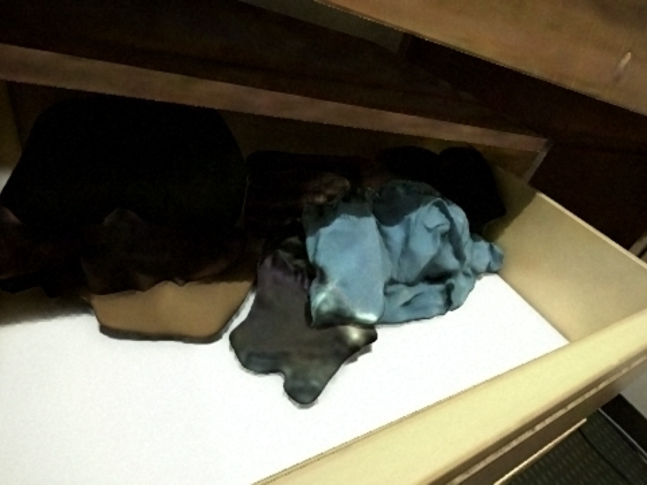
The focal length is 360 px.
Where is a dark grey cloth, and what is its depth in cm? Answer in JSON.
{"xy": [293, 342], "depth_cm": 32.6}
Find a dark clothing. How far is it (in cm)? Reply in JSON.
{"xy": [86, 255], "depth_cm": 28.0}
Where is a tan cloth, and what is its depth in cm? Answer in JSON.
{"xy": [183, 317], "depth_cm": 29.9}
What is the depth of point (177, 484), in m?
0.227
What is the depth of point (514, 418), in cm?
13.0
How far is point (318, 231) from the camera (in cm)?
34.8
